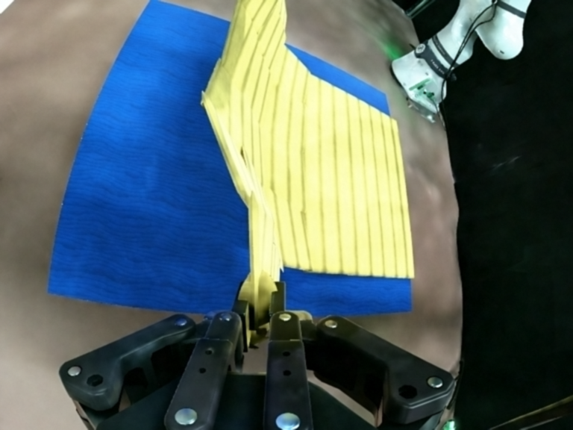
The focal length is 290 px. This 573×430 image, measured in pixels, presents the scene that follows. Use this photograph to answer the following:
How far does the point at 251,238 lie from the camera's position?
0.423ft

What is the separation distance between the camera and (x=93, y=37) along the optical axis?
354 millimetres

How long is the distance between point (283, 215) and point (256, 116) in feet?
0.360

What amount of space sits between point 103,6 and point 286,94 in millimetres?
414

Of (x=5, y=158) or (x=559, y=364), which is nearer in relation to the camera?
(x=5, y=158)

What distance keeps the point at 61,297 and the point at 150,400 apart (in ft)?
0.990

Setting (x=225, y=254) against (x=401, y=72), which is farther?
(x=401, y=72)

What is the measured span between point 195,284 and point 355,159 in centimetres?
28.3

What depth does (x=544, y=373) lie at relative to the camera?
1.286 ft

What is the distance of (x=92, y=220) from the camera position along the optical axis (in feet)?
0.746

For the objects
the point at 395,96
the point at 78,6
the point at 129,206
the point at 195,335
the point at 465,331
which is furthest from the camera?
the point at 395,96

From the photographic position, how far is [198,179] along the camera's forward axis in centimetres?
29.2

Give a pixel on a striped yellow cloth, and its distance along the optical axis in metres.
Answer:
[301, 185], 0.345 metres

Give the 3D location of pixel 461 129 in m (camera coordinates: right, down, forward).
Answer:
(0.566, -0.276, 0.801)

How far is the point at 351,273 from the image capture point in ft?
1.152

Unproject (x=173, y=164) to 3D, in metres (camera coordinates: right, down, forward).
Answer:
(-0.116, -0.052, 0.282)

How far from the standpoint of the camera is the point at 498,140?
0.657m

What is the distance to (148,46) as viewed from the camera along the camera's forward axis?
0.978 ft
